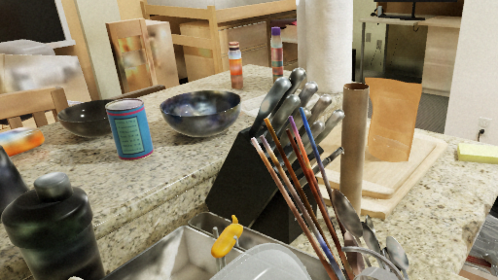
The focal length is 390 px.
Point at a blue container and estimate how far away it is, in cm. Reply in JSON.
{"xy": [123, 126], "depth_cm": 76.2}
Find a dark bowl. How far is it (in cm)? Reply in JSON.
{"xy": [209, 119], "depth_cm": 84.2}
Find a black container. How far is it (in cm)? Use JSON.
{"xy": [47, 229], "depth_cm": 46.2}
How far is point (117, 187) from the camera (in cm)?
70.5
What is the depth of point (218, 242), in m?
0.568
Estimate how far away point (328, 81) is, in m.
1.145
